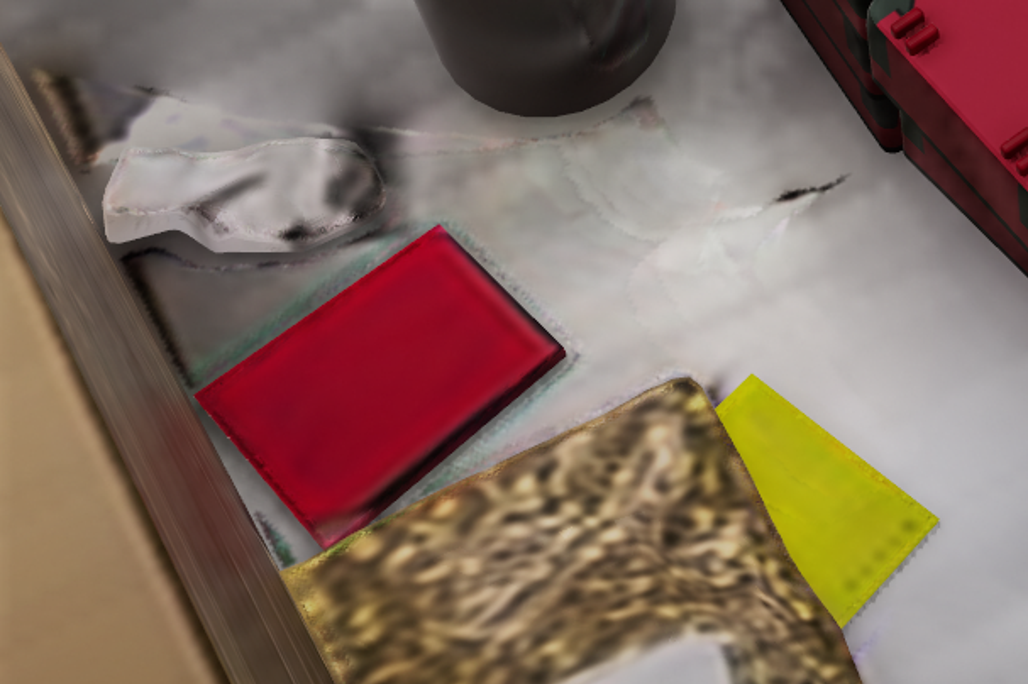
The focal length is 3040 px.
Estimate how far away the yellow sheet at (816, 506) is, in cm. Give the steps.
Actual size ≈ 8.5 cm
Edges: (719, 419), (890, 573)
Size in the image = √((890 − 719)² + (573 − 419)²) = 230 px
Distance = focal length × actual size / size in the image = 3040 × 8.5 / 230 = 112.3 cm
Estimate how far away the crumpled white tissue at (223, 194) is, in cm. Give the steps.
Actual size ≈ 10.5 cm
Edges: (105, 194), (385, 194)
Size in the image = 385 − 105 = 280 px
Distance = focal length × actual size / size in the image = 3040 × 10.5 / 280 = 114.0 cm
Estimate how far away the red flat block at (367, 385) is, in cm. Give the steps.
Actual size ≈ 11.2 cm
Edges: (261, 476), (494, 279)
Size in the image = √((494 − 261)² + (476 − 279)²) = 305 px
Distance = focal length × actual size / size in the image = 3040 × 11.2 / 305 = 111.6 cm
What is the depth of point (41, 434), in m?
0.85
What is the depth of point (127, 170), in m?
1.14
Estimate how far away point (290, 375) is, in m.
1.11
